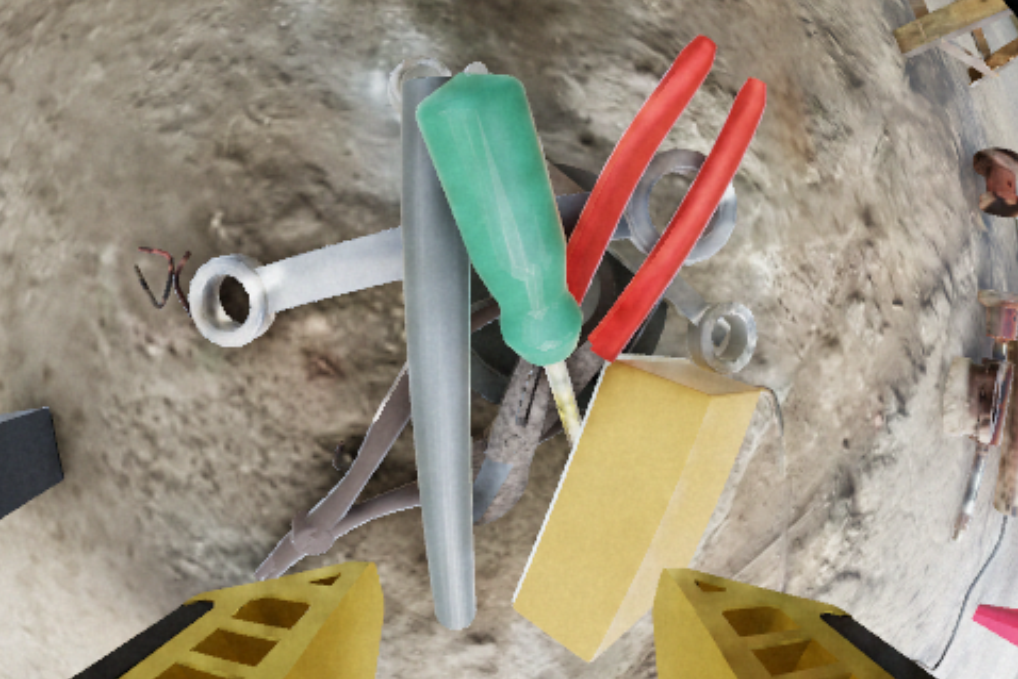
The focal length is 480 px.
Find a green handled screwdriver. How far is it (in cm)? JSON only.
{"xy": [490, 124], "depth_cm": 11.1}
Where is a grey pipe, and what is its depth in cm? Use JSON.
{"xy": [446, 454], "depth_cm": 19.1}
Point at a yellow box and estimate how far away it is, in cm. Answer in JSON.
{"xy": [586, 586], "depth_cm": 20.2}
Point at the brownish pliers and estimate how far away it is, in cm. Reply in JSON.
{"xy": [312, 537], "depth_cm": 22.0}
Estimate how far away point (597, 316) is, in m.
0.229
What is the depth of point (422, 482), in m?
0.202
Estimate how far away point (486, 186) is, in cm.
12.3
